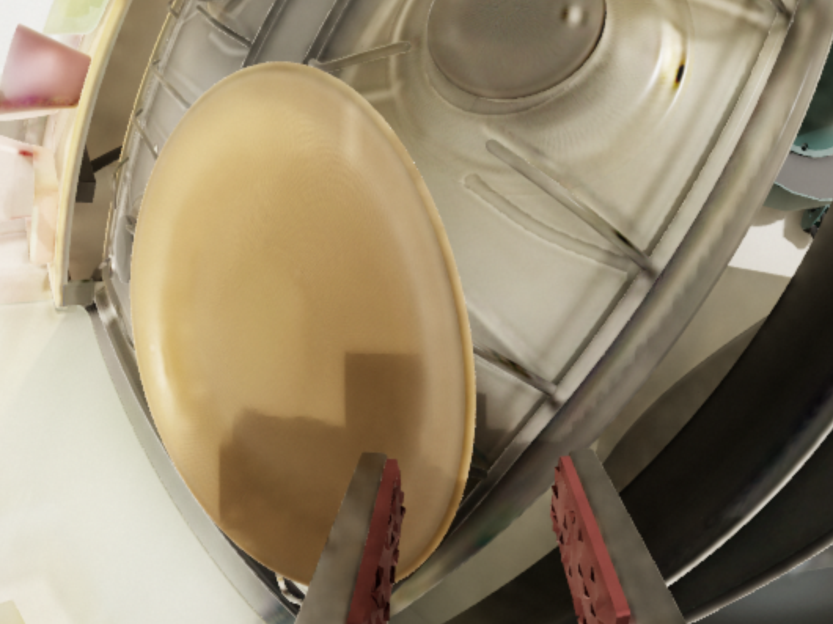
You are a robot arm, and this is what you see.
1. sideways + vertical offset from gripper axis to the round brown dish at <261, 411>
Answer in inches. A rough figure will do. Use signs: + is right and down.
(-4, 2)
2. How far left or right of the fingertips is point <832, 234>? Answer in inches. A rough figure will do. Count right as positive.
4
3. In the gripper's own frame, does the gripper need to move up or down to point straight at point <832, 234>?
up
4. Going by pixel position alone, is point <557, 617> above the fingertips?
Nope.
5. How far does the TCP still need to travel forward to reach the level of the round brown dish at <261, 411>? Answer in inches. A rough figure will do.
4
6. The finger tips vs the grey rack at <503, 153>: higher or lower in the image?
Lower.
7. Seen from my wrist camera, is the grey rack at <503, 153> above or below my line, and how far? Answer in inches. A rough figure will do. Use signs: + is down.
-3
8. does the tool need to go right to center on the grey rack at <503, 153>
Yep.
